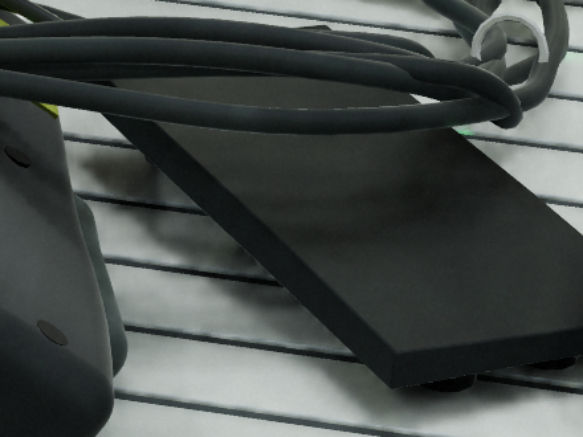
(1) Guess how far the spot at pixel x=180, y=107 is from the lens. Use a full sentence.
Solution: The estimated depth of the spot at pixel x=180, y=107 from the camera is 79.0 cm.
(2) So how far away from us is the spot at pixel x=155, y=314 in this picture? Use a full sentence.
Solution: In this image, the depth of the spot at pixel x=155, y=314 is roughly 82.7 cm.
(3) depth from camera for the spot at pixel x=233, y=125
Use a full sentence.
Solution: The spot at pixel x=233, y=125 lies at roughly 79.1 cm from the camera.
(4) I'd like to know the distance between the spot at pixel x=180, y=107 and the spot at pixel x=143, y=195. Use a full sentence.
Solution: The Euclidean distance from the spot at pixel x=180, y=107 to the spot at pixel x=143, y=195 measures 9.3 cm.
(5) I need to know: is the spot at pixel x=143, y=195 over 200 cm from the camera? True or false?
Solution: false
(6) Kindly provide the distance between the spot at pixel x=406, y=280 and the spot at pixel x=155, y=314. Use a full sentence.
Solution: Measured point to point, the spot at pixel x=406, y=280 and the spot at pixel x=155, y=314 are 5.9 cm apart.
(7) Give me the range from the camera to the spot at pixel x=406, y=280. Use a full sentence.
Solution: From the viewpoint of this photo, the spot at pixel x=406, y=280 is 80.3 cm away.
